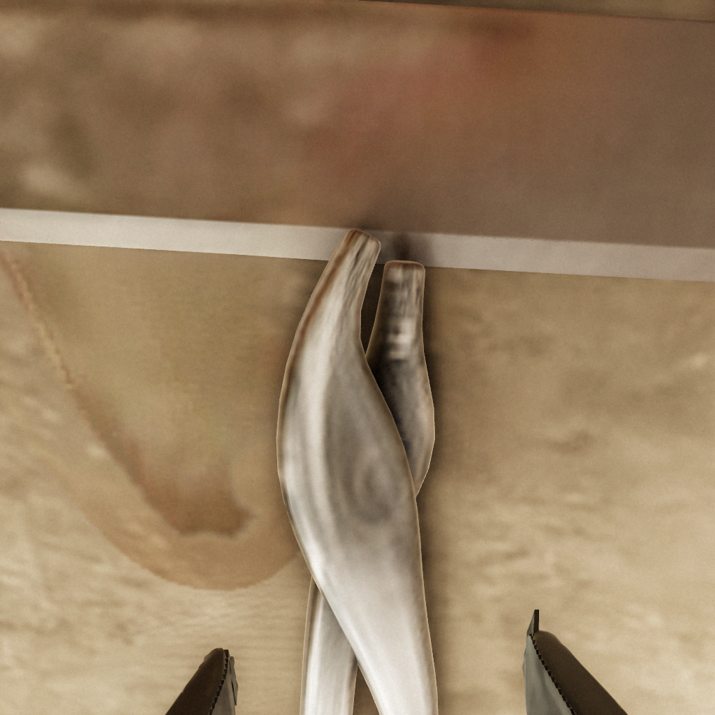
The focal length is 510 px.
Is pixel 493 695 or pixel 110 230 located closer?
pixel 110 230

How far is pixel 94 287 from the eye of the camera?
0.094m

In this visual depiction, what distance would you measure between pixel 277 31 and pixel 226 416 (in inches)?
2.64

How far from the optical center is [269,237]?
0.090m

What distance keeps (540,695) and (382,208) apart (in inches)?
3.29

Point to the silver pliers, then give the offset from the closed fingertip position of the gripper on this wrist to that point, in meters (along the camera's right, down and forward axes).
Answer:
(336,464), offset (-0.007, -0.037, -0.007)

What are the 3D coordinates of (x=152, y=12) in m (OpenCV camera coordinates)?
(-0.032, -0.055, 0.081)

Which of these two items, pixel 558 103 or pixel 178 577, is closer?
pixel 558 103

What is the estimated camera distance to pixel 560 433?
10.0 cm

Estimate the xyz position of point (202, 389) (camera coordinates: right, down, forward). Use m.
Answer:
(-0.030, 0.006, 0.098)

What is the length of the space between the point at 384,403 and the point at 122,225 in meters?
0.055

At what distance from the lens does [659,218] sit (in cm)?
8.7

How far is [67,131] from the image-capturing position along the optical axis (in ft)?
0.279

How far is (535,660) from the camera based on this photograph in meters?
0.084

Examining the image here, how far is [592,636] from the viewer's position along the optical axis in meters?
0.110

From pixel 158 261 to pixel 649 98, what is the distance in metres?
0.088

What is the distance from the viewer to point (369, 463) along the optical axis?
3.34 inches

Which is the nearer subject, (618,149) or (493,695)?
(618,149)
